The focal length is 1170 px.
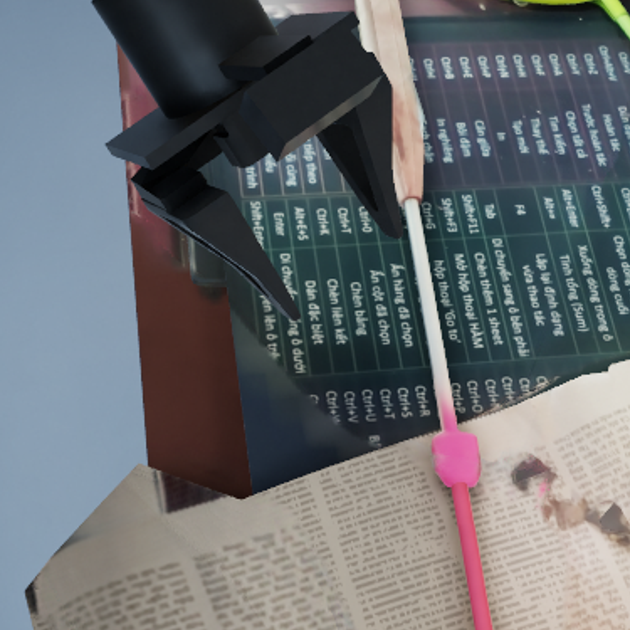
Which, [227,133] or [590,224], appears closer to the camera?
[227,133]

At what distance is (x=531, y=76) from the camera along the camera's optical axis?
0.719 m

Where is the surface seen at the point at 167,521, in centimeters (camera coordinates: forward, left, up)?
(57.1, 7.1, -10.0)

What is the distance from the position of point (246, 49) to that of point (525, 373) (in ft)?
0.878

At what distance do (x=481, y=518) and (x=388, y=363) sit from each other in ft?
0.324

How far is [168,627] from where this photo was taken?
0.547 m

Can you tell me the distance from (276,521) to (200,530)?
0.121 ft

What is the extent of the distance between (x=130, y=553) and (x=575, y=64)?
40.3 centimetres

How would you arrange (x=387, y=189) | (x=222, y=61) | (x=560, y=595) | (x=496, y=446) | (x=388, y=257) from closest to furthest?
(x=222, y=61) → (x=387, y=189) → (x=560, y=595) → (x=496, y=446) → (x=388, y=257)

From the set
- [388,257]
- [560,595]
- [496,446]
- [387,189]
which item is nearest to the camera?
[387,189]

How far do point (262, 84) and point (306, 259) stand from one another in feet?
0.866

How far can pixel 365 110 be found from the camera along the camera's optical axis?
470 millimetres

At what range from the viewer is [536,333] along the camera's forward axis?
631 millimetres

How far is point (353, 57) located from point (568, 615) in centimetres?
28.9

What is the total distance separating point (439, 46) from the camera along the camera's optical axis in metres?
0.725

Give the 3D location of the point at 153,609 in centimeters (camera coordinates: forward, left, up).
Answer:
(55.2, 7.5, -13.7)

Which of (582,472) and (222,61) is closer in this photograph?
(222,61)

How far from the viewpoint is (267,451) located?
1.926 feet

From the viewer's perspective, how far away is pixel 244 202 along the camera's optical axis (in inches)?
25.89

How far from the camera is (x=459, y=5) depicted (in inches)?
29.25

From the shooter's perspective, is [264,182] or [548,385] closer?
[548,385]

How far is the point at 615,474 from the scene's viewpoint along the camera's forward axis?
1.883 feet

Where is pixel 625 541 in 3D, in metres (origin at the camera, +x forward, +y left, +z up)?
(0.558, -0.148, -0.108)
